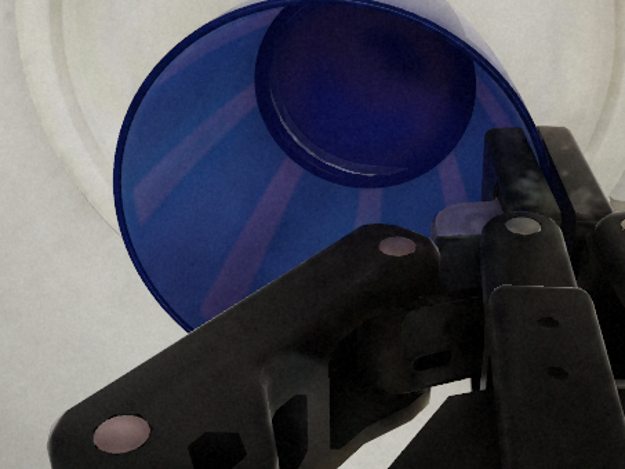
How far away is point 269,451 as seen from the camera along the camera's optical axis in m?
0.089

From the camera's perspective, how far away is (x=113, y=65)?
0.268 metres

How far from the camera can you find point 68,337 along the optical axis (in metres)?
0.343

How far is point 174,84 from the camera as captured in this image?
0.169 metres

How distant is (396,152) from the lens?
226 millimetres

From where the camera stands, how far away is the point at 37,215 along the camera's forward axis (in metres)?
0.318

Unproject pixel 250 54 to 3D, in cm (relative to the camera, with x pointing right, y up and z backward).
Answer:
(-1.5, 4.2, -21.0)

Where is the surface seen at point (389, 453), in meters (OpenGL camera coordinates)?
(0.030, -0.086, -0.351)

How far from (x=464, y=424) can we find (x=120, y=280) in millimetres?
247

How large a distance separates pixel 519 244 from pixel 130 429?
5.9 centimetres

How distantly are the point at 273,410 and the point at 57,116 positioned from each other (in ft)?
0.606

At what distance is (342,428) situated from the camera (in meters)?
0.124

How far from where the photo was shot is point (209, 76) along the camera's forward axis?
0.622 ft

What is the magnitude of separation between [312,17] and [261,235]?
0.054m

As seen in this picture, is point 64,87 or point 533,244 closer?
point 533,244

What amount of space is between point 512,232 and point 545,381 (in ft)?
0.126

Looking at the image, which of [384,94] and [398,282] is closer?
[398,282]

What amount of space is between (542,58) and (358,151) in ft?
0.222

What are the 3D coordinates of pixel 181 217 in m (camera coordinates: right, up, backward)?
(-0.027, 0.004, -0.185)

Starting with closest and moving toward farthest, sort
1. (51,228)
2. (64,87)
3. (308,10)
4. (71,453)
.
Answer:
(71,453), (308,10), (64,87), (51,228)

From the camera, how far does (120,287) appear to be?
32.9 cm

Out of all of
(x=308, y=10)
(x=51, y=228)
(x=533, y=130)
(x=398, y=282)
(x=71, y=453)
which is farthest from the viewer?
(x=51, y=228)
